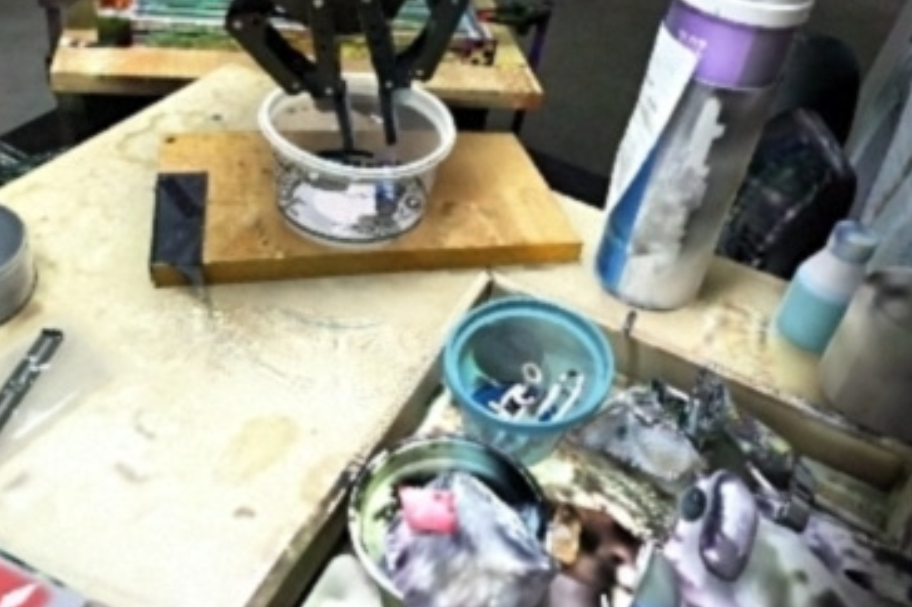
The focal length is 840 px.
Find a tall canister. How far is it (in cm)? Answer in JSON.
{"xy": [672, 184], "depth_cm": 47.4}
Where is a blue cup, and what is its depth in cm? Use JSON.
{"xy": [522, 410], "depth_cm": 40.8}
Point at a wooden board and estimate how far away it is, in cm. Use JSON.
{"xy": [199, 201], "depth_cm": 52.3}
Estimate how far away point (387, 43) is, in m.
0.456
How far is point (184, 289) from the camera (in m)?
0.486
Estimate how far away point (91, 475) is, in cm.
38.2
